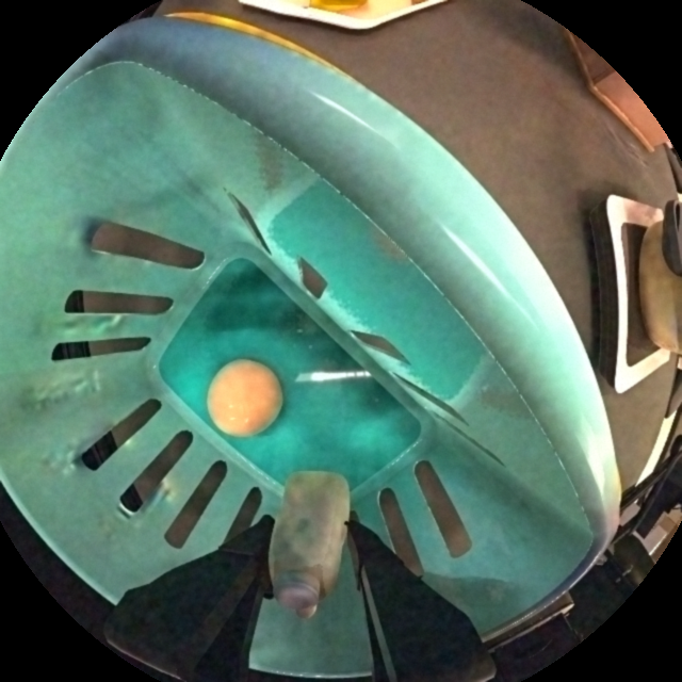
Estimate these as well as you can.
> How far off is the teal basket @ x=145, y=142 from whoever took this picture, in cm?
4.2 cm from the camera.
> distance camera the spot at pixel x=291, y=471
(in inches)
6.5 in.
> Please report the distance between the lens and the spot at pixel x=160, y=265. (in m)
It's about 0.104 m away.
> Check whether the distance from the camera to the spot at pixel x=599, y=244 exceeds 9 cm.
yes
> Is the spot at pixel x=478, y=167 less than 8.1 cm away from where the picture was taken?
no
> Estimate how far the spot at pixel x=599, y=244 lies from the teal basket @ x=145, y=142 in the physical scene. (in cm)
~25.7 cm
